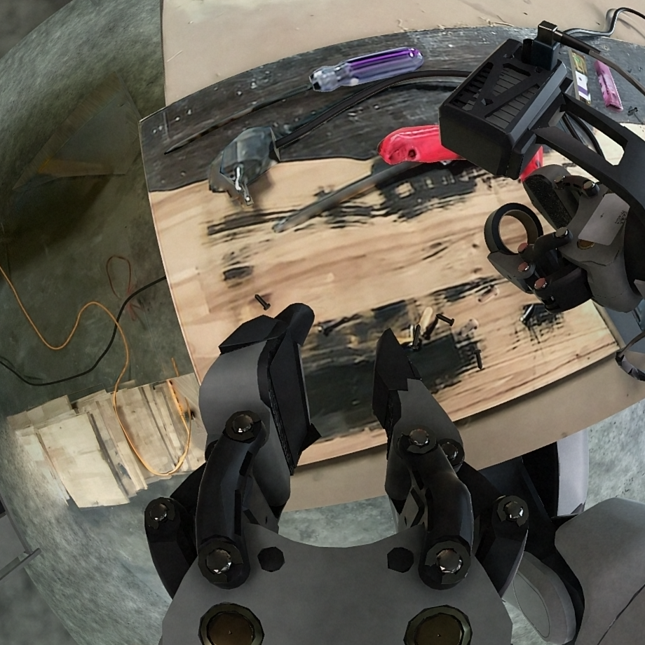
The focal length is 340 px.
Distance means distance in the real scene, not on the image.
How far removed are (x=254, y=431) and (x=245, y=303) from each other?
0.636 feet

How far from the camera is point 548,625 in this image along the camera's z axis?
0.818ft

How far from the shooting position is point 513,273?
189 millimetres

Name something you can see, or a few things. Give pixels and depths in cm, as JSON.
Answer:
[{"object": "black power cord", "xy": [242, 164], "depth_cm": 23.0}, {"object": "black tape roll", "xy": [493, 234], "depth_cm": 22.5}, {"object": "pink rectangular block", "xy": [611, 102], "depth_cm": 20.7}, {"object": "long thin multicoloured bar", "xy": [585, 98], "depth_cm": 21.3}, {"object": "purple handled screwdriver", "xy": [331, 78], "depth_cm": 22.3}]

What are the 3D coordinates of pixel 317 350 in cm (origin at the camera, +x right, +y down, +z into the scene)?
(-0.3, 2.1, 25.8)

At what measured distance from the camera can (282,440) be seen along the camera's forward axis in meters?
0.100

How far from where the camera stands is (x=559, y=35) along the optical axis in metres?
0.071

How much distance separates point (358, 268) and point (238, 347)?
6.95 inches

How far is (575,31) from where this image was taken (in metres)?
0.197

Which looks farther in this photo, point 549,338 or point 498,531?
point 549,338

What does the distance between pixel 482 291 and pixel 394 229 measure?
0.085 metres

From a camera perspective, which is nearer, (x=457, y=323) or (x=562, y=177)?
(x=562, y=177)

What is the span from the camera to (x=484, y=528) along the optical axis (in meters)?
0.066

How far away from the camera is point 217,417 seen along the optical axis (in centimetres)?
8.7

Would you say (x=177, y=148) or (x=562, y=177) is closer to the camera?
(x=562, y=177)

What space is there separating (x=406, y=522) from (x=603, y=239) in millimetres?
159

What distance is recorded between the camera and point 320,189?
9.86 inches

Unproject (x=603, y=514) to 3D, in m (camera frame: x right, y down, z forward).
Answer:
(0.394, 0.270, 0.304)
